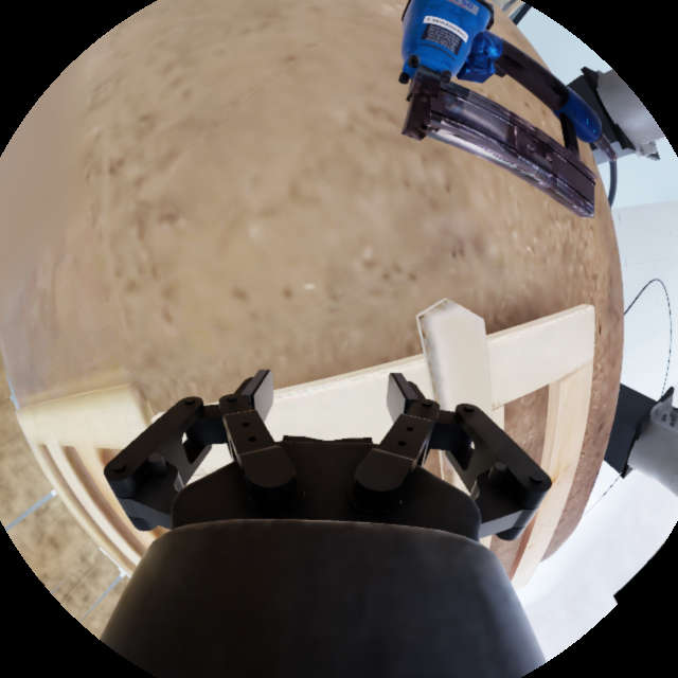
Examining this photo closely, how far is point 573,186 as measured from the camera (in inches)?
6.76

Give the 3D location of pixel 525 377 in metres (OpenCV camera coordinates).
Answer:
(0.195, 0.040, 0.226)

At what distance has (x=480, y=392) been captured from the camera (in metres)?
0.217

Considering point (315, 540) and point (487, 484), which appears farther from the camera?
point (487, 484)

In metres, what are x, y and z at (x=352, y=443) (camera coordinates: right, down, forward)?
(0.004, 0.035, 0.084)

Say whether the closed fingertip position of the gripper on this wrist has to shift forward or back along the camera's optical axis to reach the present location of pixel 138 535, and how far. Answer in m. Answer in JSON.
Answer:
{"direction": "forward", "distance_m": 0.149}

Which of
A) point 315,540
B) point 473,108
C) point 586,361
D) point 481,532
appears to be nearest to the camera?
point 315,540

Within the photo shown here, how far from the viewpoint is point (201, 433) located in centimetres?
9.9

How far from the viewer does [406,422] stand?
0.086 metres

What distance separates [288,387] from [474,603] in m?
0.242

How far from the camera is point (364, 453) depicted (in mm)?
78

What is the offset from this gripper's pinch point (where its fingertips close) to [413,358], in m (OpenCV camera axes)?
(0.073, -0.010, 0.082)

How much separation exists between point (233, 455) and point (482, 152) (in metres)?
0.281

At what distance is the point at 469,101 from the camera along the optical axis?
0.146m

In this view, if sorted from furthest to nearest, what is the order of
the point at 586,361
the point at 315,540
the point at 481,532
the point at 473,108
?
1. the point at 586,361
2. the point at 473,108
3. the point at 481,532
4. the point at 315,540

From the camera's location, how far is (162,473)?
63mm

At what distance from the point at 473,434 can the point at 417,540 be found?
76 mm

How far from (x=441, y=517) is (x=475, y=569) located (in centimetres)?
3.4

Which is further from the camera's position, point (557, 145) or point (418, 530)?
point (557, 145)

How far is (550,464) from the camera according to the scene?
0.256m

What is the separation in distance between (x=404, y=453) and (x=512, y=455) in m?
0.040

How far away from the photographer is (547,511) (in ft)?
0.924

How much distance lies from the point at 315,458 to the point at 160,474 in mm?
51

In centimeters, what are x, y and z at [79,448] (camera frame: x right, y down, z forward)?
(-42.7, 18.1, 25.9)

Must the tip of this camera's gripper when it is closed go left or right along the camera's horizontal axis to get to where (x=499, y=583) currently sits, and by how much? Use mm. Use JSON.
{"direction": "right", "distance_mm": 27}

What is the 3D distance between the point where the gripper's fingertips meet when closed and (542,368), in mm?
235

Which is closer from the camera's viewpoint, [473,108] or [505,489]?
[505,489]
